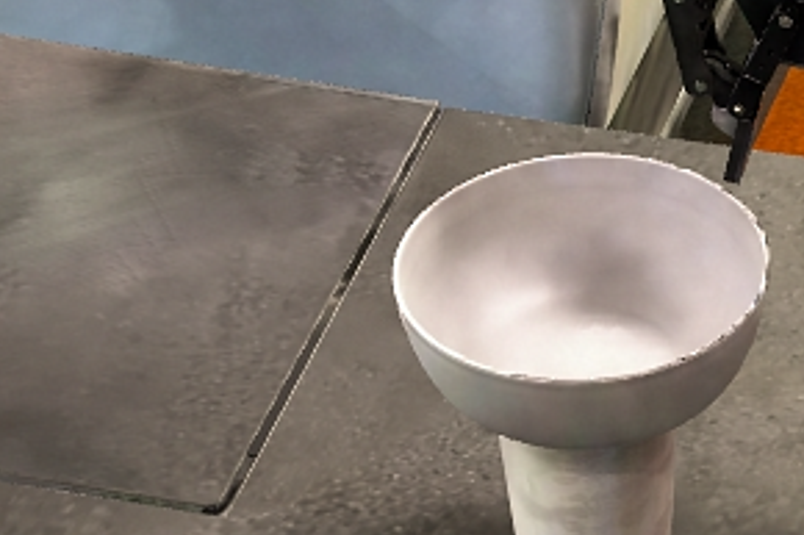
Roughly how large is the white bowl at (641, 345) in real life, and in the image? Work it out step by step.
Actual size ≈ 17.1 cm
Edge pixels: (397, 302), (764, 302)
Size in pixels = 764 − 397 = 367 px
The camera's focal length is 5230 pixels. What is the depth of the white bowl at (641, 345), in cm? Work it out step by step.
Distance = focal length × actual size / size in pixels = 5230 × 17.1 / 367 = 243.7 cm
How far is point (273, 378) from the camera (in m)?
2.649
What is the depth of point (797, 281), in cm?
270.8
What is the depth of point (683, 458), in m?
2.594
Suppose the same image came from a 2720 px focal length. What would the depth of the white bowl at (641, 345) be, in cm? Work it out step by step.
Distance = focal length × actual size / size in pixels = 2720 × 17.1 / 367 = 126.7 cm
